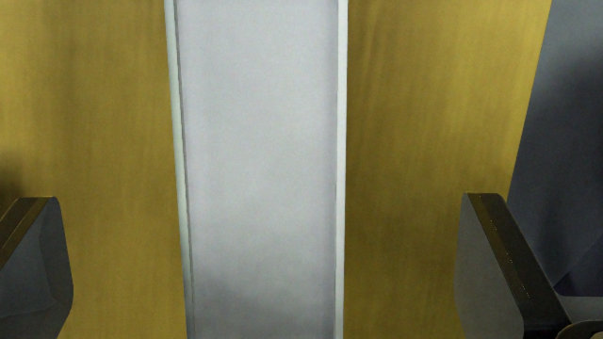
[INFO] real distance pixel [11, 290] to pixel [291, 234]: 66 millimeters
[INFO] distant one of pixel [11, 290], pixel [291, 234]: Pixel [291, 234]
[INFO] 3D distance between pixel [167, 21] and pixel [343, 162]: 44 millimeters
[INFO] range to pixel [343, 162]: 145 millimeters
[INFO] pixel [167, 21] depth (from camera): 136 millimeters
